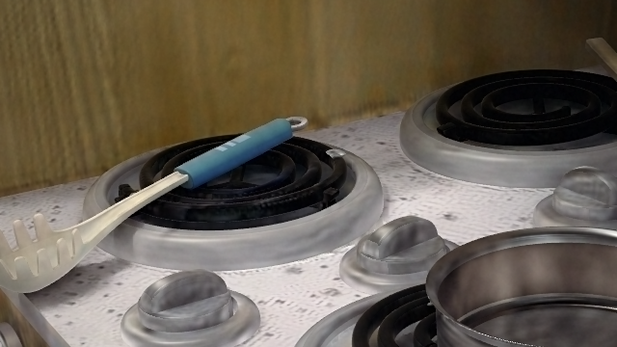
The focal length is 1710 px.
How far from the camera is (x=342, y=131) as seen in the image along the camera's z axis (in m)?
0.87

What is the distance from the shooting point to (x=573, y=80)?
33.96 inches

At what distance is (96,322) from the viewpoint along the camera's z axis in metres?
0.67

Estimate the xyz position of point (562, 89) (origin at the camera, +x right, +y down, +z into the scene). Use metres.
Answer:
(0.127, -0.042, 0.854)

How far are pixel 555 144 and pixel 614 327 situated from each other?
0.695 feet

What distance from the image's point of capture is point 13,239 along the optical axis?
75.7cm

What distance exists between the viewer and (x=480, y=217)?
0.75 meters

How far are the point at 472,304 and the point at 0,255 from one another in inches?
8.34

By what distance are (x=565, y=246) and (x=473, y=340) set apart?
3.25 inches

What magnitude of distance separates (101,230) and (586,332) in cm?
22.0

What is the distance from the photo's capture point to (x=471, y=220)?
748mm

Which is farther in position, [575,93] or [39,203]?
[575,93]

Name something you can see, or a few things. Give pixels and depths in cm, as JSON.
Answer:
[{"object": "wooden spatula", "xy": [609, 61], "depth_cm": 84.3}, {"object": "stove knob", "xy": [411, 254], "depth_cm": 68.6}, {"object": "cream utensil", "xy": [49, 251], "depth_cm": 71.7}]

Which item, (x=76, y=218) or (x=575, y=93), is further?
(x=575, y=93)

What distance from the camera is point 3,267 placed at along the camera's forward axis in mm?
680

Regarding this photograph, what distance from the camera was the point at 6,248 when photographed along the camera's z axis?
70.9 centimetres

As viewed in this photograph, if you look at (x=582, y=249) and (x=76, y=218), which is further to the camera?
(x=76, y=218)

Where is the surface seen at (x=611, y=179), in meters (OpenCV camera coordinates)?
(0.129, 0.003, 0.727)
